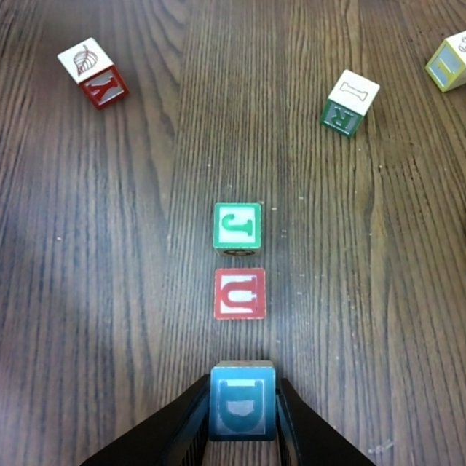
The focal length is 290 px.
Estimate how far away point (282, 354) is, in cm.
19.6
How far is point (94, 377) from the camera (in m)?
0.188
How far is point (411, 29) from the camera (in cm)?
27.3
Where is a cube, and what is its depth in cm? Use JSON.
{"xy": [231, 384], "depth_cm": 13.4}
